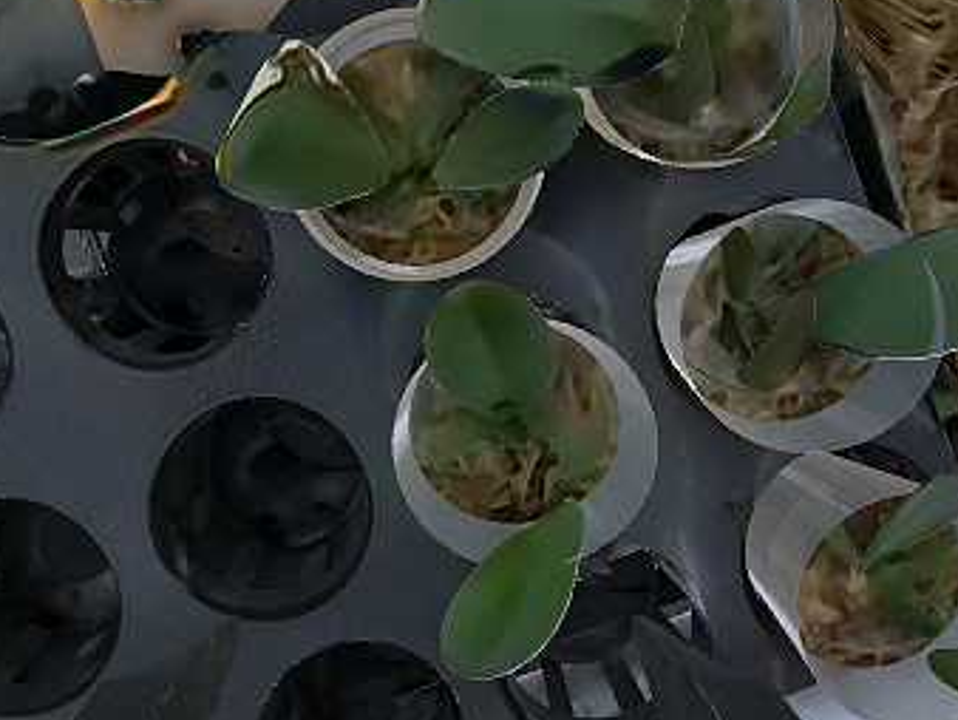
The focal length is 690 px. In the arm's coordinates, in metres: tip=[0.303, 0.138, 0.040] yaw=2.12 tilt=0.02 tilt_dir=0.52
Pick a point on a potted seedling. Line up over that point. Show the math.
Potted seedling: pixel (497, 389)
Spot straight below the gripper: (436, 485)
Offset right in the image ≈ 0.017 m
Offset up in the image ≈ 0.036 m
Image right, in the arm's axes = (cos(yaw), sin(yaw)) = (cos(2.12), sin(2.12)) = (-0.522, 0.853)
Image up, in the arm's axes = (-sin(yaw), cos(yaw)) = (-0.853, -0.522)
Move = offset right × image right + offset up × image up = 0.017 × (-0.522, 0.853) + 0.036 × (-0.853, -0.522) = (-0.040, -0.004) m
Goal = tip + move = (0.303, 0.138) + (-0.040, -0.004) = (0.263, 0.134) m
Length of the move = √((-0.040)² + (-0.004)²) = 0.040 m
Lined up before the move (within 0.02 m)? 0.040 ≥ 0.02, so no
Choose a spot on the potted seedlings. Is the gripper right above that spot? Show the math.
Potted seedlings: pixel (599, 7)
Spot straight below the gripper: (436, 485)
Offset right in the image ≈ 0.046 m
Offset up in the image ≈ 0.148 m
Image right, in the arm's axes = (cos(yaw), sin(yaw)) = (cos(2.12), sin(2.12)) = (-0.522, 0.853)
Image up, in the arm's axes = (-sin(yaw), cos(yaw)) = (-0.853, -0.522)
Move = offset right × image right + offset up × image up = 0.046 × (-0.522, 0.853) + 0.148 × (-0.853, -0.522) = (-0.150, -0.038) m
Goal = tip + move = (0.303, 0.138) + (-0.150, -0.038) = (0.153, 0.100) m
Length of the move = √((-0.150)² + (-0.038)²) = 0.155 m
Lined up (within 0.02 m)? 0.155 ≥ 0.02, so no
